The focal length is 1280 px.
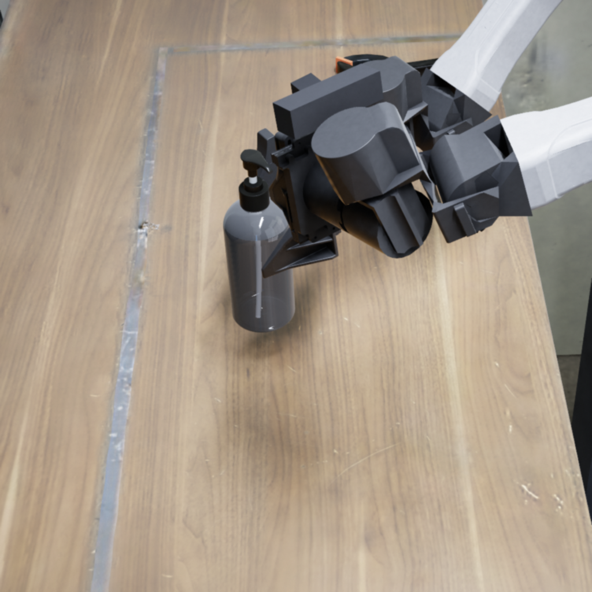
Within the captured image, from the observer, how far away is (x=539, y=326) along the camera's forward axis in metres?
1.413

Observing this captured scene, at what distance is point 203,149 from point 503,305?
1.587 feet

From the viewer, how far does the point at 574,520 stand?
1214 mm

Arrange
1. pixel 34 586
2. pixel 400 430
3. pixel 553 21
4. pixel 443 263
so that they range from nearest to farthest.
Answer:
pixel 34 586 < pixel 400 430 < pixel 443 263 < pixel 553 21

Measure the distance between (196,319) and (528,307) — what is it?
1.223ft

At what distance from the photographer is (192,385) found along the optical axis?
4.501 ft

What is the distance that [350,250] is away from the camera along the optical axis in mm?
1526

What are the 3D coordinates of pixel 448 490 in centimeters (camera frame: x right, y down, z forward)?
(14.8, 18.9, 124.8)

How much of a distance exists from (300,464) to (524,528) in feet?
0.748

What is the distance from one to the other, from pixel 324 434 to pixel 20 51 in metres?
0.897

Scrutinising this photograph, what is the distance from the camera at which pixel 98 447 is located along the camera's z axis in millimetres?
1312

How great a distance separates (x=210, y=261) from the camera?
5.000ft

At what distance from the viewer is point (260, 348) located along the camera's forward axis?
4.623 ft

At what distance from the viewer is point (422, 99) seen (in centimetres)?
136.7

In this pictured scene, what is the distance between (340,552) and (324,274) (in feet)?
1.304

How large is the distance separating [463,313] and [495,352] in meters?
0.071

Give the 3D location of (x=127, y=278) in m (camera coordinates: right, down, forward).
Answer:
(-0.198, -0.020, 1.508)

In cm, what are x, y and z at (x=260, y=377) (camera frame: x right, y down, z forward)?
(-3.8, 8.8, 137.5)

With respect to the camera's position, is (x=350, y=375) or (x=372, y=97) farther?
(x=350, y=375)

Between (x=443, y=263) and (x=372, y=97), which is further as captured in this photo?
(x=443, y=263)

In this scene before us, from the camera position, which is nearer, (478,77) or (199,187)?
(478,77)

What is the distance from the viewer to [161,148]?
170.3 centimetres

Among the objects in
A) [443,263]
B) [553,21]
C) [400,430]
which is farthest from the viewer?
[553,21]
